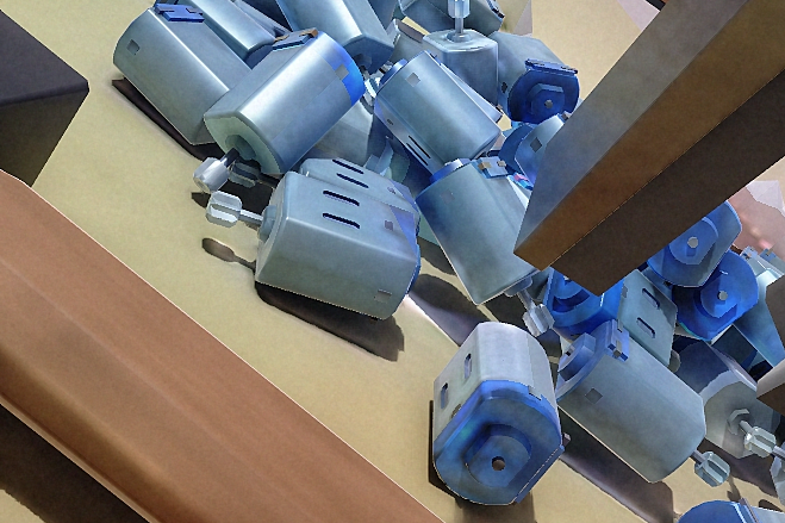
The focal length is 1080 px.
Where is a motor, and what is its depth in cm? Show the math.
Location: (294, 76)
Edge pixels: (203, 121), (365, 92)
Size in the image = sqrt((365 - 203)^2 + (121 - 92)^2) = 165 px
Physical size ≈ 3.0 cm
Depth = focal length * physical size / size in the image = 1080 * 3.0 / 165 = 19.6 cm
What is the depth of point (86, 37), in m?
0.222
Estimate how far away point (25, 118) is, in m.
0.132
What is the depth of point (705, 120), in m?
0.105
